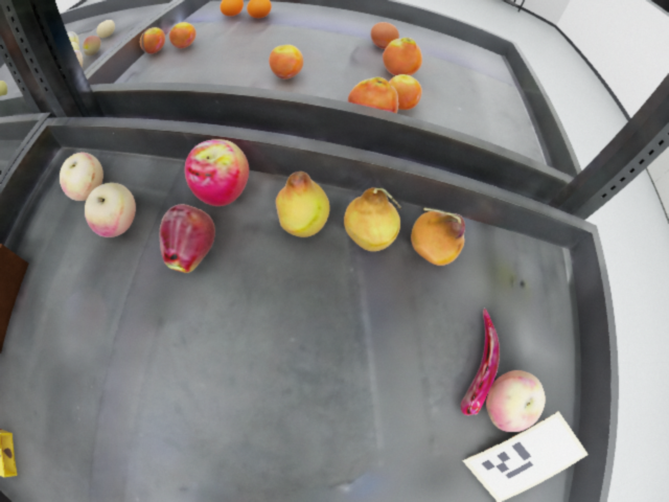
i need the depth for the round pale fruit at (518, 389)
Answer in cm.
30.6 centimeters
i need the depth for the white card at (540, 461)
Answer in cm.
28.4 centimeters
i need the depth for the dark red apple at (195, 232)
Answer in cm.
35.4 centimeters
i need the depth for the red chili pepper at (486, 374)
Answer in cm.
35.4 centimeters
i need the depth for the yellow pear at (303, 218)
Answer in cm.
39.3 centimeters
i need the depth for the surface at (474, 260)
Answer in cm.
45.8 centimeters
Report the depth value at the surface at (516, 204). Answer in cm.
43.2 centimeters
